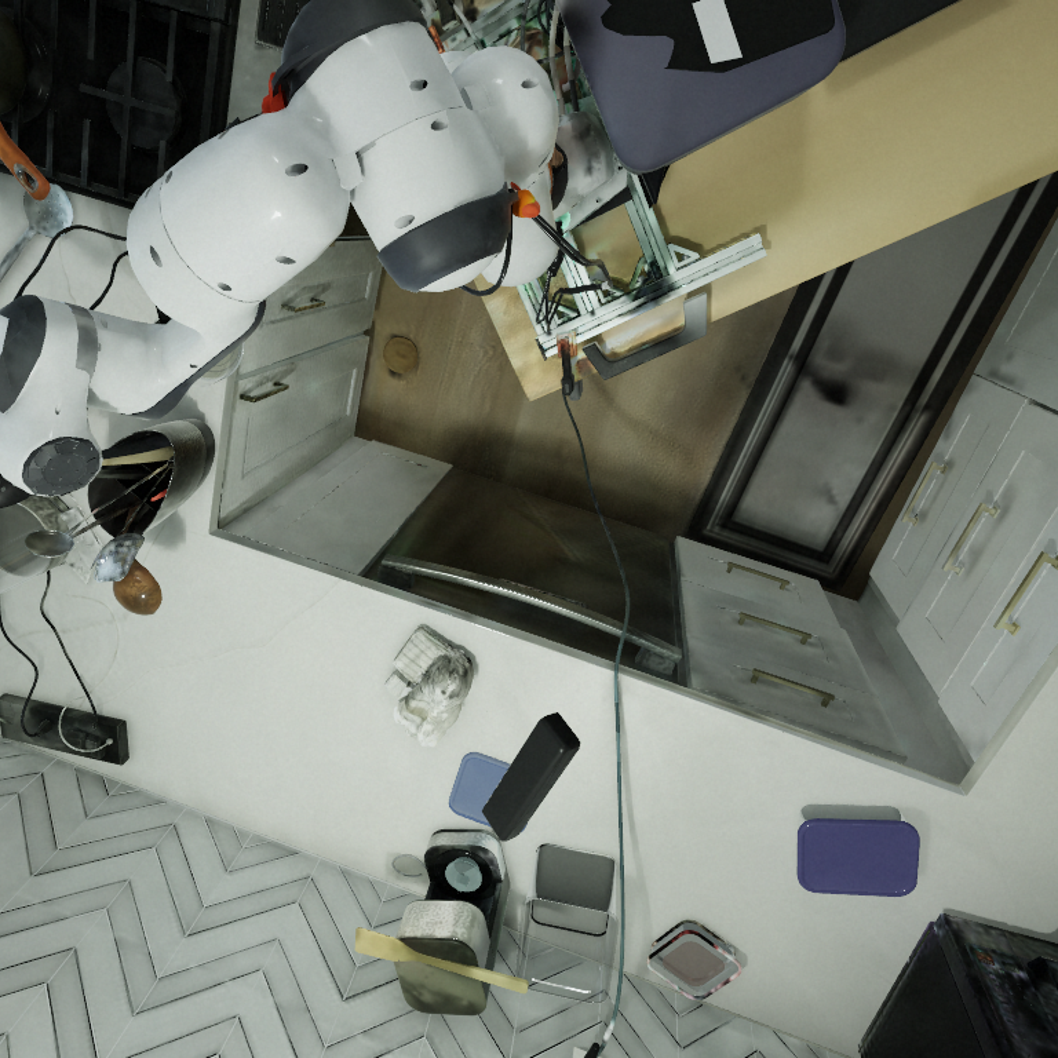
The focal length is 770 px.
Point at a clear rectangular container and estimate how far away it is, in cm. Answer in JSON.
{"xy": [568, 908], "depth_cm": 149.9}
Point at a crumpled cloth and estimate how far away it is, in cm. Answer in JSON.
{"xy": [438, 696], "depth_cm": 125.9}
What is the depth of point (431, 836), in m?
1.486
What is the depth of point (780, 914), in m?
1.401
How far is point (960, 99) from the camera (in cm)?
108.1
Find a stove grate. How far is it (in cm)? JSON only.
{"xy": [175, 21], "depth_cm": 104.1}
